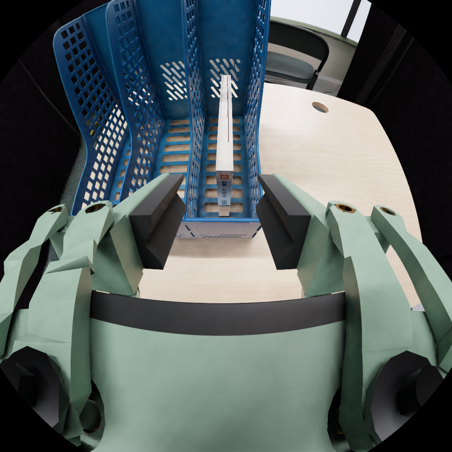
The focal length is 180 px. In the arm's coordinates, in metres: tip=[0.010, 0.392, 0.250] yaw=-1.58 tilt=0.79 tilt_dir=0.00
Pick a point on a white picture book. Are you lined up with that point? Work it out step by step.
White picture book: at (223, 196)
Where the gripper would land, going straight down: (222, 245)
Offset right in the picture ≈ 0.002 m
Offset up in the picture ≈ 0.042 m
Picture right, in the arm's axes = (cos(yaw), sin(yaw)) = (cos(-1.58), sin(-1.58)) = (-0.009, -1.000)
Picture up, in the arm's axes = (-sin(yaw), cos(yaw)) = (1.000, -0.009)
Move = offset right × picture right + offset up × picture up = 0.002 × (-0.009, -1.000) + 0.042 × (1.000, -0.009) = (0.042, -0.002) m
New position = tip + move = (0.010, 0.392) + (0.042, -0.002) = (0.052, 0.390) m
Length of the move = √(0.042² + (-0.002)²) = 0.042 m
Lined up (within 0.02 m)? 0.042 ≥ 0.02, so no
